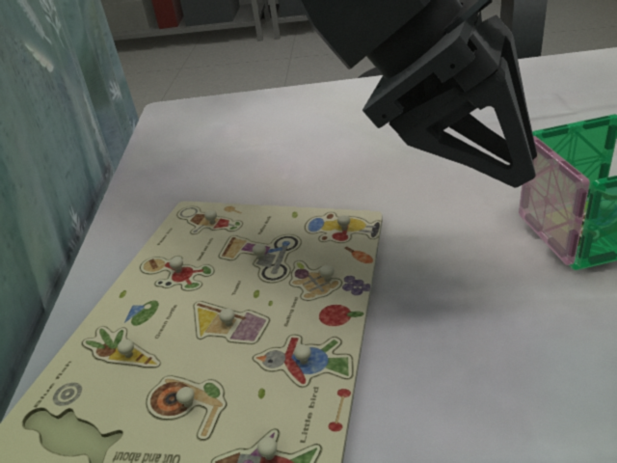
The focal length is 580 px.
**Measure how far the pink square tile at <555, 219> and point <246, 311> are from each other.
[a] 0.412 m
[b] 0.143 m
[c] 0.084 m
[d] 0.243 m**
d

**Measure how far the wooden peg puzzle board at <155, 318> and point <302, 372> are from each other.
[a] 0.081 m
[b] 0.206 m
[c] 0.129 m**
c

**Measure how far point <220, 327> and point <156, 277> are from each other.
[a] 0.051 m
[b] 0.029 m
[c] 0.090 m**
c

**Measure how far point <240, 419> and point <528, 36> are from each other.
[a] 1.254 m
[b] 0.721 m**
b

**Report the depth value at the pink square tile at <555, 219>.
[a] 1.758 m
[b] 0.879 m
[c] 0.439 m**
c

